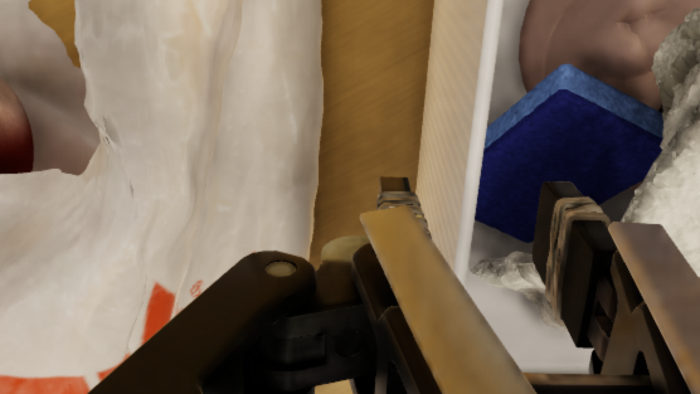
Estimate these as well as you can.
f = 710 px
Question: From the camera, how far is the spot at x=14, y=22?
A. 13.4 in B. 7.0 in
Answer: A.

Question: Please give distance of the spot at x=40, y=103 from the spot at x=363, y=136.
A. 3.1 in B. 13.3 in C. 6.4 in
Answer: C.

Question: I want to know how far the spot at x=92, y=237 is from the camera.
A. 22.0 in B. 6.8 in C. 14.9 in D. 10.0 in
Answer: D.

Question: From the camera, how far is the spot at x=363, y=136?
A. 32.6 in B. 14.8 in
Answer: B.

Question: how far is it the spot at x=553, y=285 to the spot at x=14, y=22
A. 11.6 in B. 34.9 in C. 20.2 in D. 6.7 in
Answer: A.

